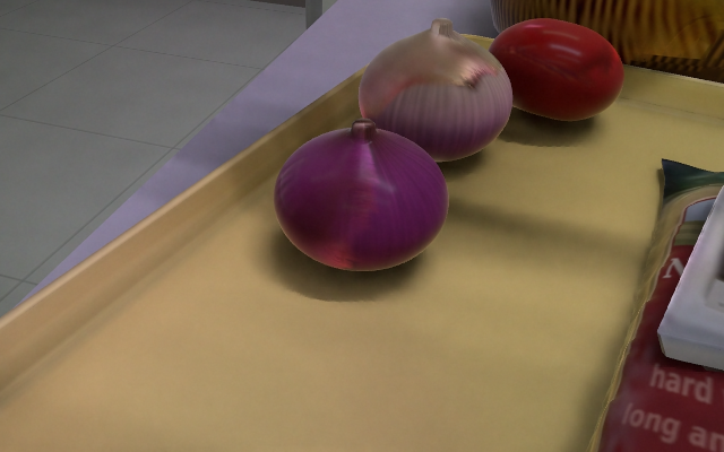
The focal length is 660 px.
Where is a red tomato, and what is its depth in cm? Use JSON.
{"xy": [570, 68], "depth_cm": 33.0}
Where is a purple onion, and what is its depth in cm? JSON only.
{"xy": [388, 210], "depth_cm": 23.4}
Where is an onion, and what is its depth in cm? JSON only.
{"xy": [471, 107], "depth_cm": 29.9}
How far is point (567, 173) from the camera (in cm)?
33.3
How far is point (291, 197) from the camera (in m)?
0.243
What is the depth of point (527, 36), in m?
0.341
